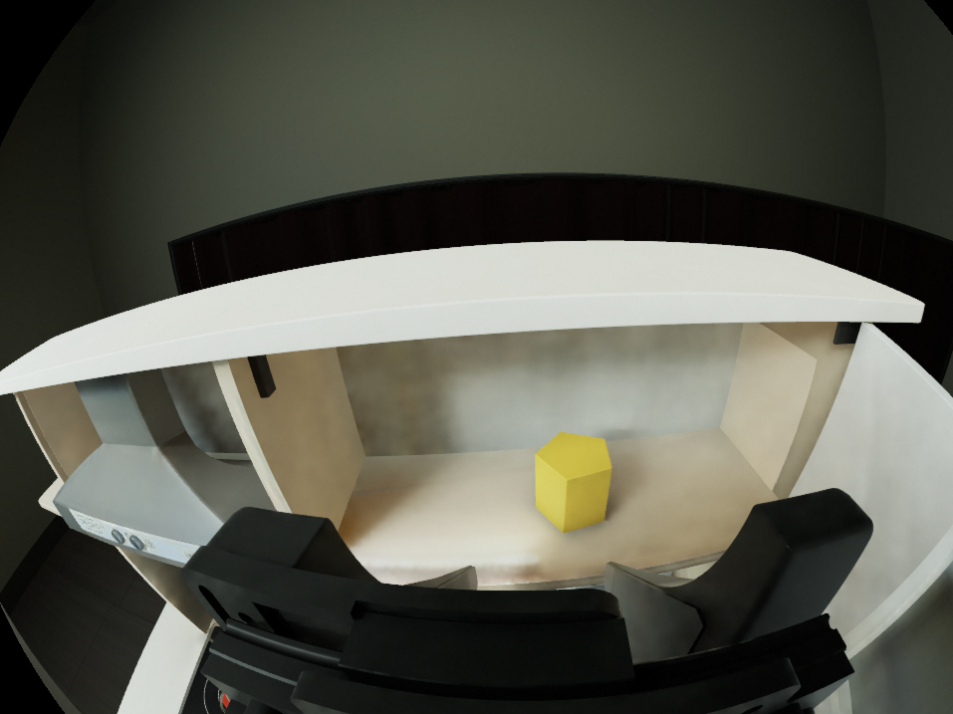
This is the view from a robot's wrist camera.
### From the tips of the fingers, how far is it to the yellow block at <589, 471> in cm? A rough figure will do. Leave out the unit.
6

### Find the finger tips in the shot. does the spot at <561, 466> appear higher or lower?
higher

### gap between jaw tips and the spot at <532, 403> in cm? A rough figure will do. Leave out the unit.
12

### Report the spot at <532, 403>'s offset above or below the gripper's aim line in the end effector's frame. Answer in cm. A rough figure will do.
2 up

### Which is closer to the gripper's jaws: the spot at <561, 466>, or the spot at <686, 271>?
spot at <561, 466>

